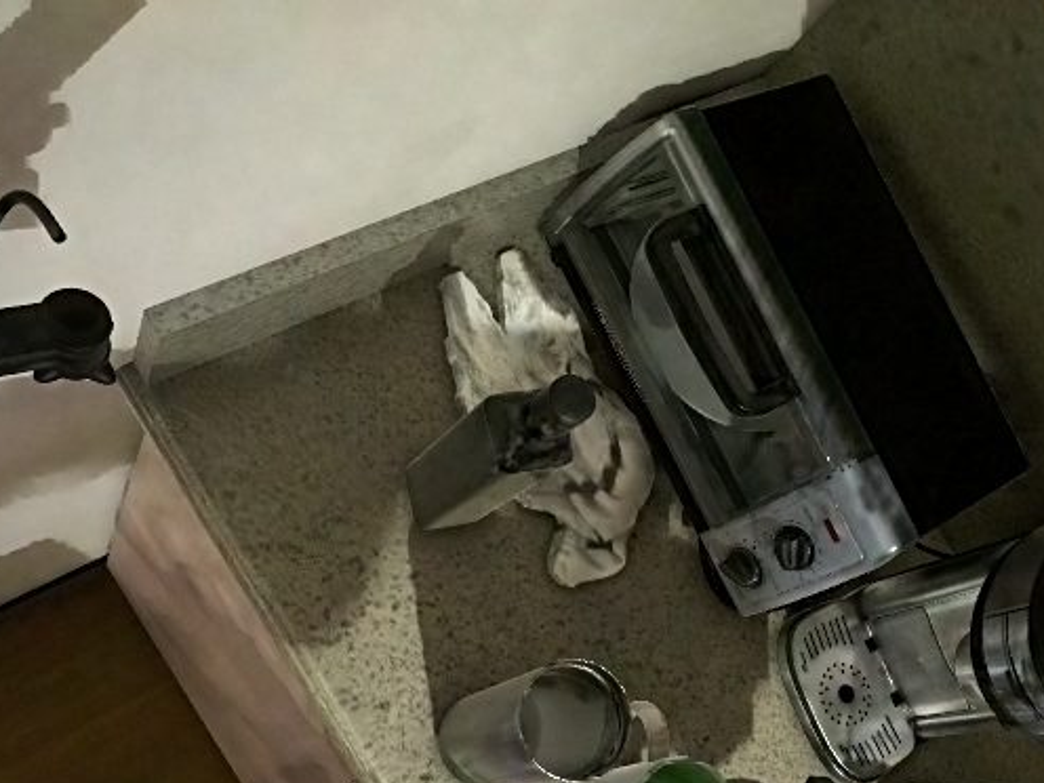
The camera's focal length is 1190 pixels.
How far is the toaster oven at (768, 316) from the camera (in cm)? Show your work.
True size: about 37.6 cm
Edges: (664, 116), (893, 557)
Size in the image = sqrt((893 - 664)^2 + (557 - 116)^2) = 497 px
Distance from the camera = focal length * true size / size in the image = 1190 * 37.6 / 497 = 90.0 cm
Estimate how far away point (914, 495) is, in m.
0.928
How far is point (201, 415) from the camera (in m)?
0.889
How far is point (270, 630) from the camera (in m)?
0.886
